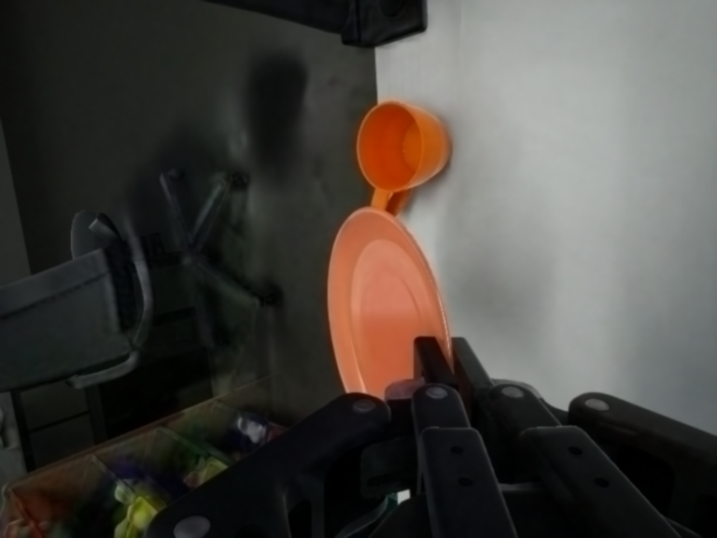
[request] Need depth of the surface at (x=610, y=168) from the camera.
A. 1.731 metres B. 0.931 metres C. 0.501 metres D. 0.269 metres
[reply] D.
[request] I need to know which is nearer the camera, the orange mug at pixel (x=398, y=131) or the chair at pixel (x=95, y=300).
A. the orange mug B. the chair
[reply] A.
[request] I'm trying to figure out if the surface at (x=644, y=296) or the surface at (x=502, y=486) is closer to the camera. Which?
A. the surface at (x=502, y=486) B. the surface at (x=644, y=296)
[reply] A.
